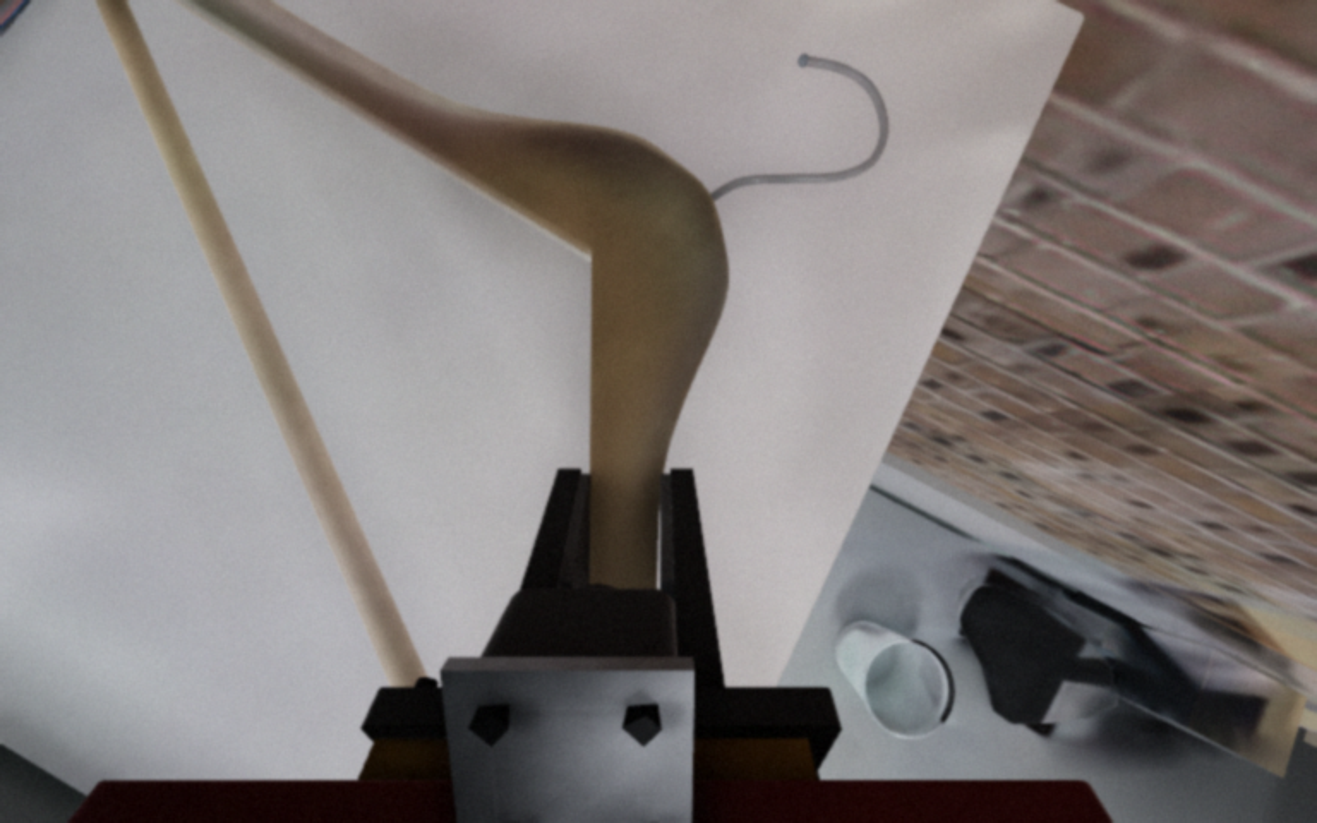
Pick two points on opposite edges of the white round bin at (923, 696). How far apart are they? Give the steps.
Actual span ≈ 26.3 cm
Opposite edges: (861, 697), (936, 650)
Apparent span = √((936 − 861)² + (697 − 650)²) = 89 px
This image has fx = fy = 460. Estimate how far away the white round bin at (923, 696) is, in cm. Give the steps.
Depth = focal length × actual span ÷ apparent span = 460 × 26.3 ÷ 89 = 135.9 cm
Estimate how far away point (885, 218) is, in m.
0.211
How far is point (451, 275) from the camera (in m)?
0.203
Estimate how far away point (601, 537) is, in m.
0.131
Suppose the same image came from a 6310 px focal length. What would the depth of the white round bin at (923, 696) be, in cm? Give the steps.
Depth = focal length × actual span ÷ apparent span = 6310 × 26.3 ÷ 89 = 1864.6 cm
